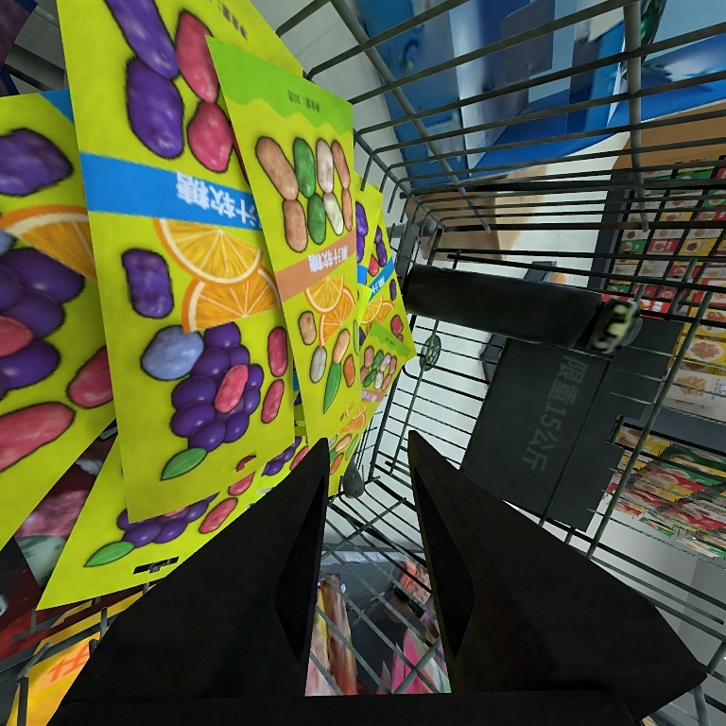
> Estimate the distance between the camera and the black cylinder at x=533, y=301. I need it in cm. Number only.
26.3
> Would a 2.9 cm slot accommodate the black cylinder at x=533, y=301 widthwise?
Nope
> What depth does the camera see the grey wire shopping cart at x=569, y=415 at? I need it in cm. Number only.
30.5
